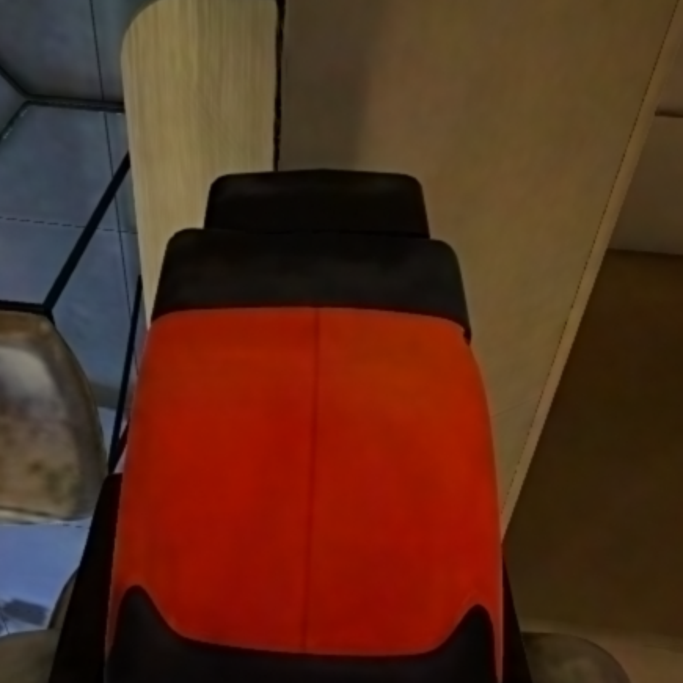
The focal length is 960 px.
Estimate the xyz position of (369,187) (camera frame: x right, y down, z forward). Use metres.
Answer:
(0.004, -0.022, 0.135)

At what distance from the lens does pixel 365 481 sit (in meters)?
0.101

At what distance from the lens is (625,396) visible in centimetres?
51.9

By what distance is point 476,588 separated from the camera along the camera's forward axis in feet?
0.318

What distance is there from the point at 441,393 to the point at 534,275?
0.154m

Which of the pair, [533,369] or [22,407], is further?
[22,407]

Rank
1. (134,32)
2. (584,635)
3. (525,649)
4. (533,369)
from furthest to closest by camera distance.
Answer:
(134,32), (584,635), (533,369), (525,649)

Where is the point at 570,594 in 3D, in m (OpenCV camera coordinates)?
(0.102, 0.113, 0.439)

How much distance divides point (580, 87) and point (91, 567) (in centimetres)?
14.9

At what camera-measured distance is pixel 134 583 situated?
0.099 meters

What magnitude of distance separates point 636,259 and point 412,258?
0.500 metres

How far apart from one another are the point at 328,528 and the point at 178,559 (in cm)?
1.6

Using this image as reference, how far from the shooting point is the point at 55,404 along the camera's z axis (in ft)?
3.953

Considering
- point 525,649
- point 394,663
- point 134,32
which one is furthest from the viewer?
point 134,32

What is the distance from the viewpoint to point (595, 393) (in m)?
0.519

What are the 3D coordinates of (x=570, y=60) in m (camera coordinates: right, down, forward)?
(0.048, -0.059, 0.203)

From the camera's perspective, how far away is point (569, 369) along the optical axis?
0.530 metres

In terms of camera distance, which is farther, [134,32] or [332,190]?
[134,32]

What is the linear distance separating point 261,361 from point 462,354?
23 mm

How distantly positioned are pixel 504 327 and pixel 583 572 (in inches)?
8.73

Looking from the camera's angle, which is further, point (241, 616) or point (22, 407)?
point (22, 407)

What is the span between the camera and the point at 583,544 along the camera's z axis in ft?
1.497

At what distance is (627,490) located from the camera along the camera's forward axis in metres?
0.478
